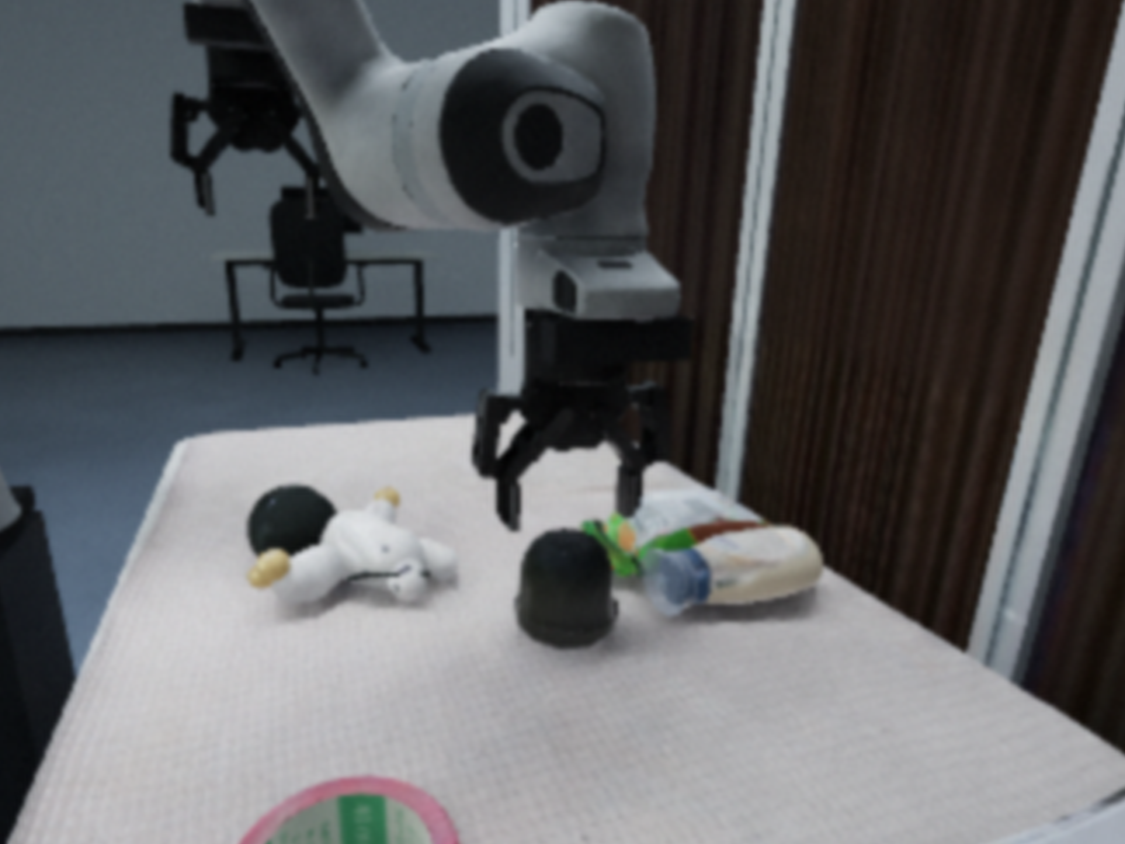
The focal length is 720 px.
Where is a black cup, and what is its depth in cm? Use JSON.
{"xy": [553, 564], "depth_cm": 53.1}
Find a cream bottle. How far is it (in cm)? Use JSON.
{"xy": [782, 564], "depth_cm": 58.9}
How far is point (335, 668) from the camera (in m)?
0.52
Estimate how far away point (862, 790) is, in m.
0.41
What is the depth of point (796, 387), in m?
1.08
